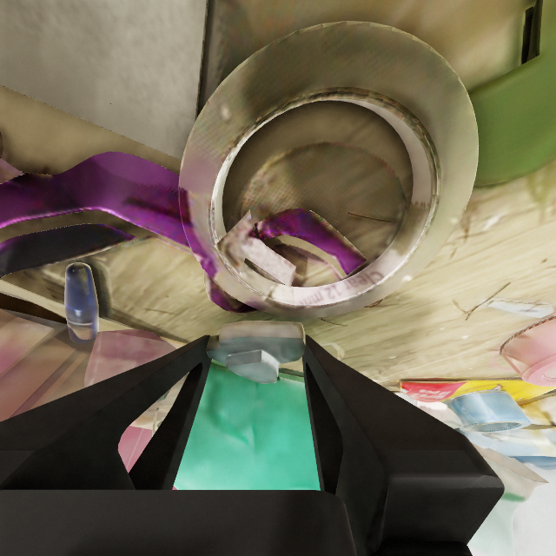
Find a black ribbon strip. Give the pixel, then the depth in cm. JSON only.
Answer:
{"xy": [57, 243], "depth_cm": 7.5}

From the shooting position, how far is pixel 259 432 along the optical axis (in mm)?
123

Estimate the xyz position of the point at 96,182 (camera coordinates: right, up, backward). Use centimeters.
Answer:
(-6.1, 3.2, -6.5)

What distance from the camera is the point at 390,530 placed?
0.036 metres

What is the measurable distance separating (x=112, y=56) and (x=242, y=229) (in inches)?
2.06

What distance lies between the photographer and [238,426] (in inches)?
4.77

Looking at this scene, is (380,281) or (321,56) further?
(380,281)

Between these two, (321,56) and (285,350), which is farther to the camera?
(285,350)

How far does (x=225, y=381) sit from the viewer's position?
13.9 cm

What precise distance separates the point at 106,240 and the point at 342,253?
95 millimetres

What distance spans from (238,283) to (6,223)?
0.090m

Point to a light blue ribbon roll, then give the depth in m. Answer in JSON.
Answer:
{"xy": [492, 410], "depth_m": 0.181}

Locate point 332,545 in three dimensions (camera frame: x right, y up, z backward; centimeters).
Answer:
(0.7, -3.3, -2.4)

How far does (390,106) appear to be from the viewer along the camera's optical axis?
0.046 m

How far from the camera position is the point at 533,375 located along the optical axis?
130mm

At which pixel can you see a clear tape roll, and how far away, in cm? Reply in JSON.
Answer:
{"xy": [245, 96], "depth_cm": 4.5}

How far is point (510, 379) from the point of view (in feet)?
0.599

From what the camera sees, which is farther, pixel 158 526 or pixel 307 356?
pixel 307 356

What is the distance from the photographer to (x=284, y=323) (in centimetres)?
9.7
